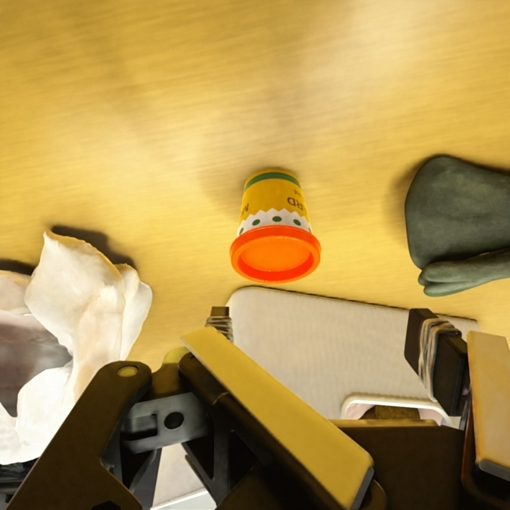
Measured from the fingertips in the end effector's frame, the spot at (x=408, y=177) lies 0.07 m right, 0.05 m up and 0.10 m forward.
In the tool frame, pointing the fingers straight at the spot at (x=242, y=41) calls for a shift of 0.03 m left and 0.11 m up.
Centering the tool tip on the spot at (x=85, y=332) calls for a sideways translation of 0.13 m left.
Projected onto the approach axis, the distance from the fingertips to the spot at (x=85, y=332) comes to 0.10 m.
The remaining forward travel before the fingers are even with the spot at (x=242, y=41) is 0.05 m.
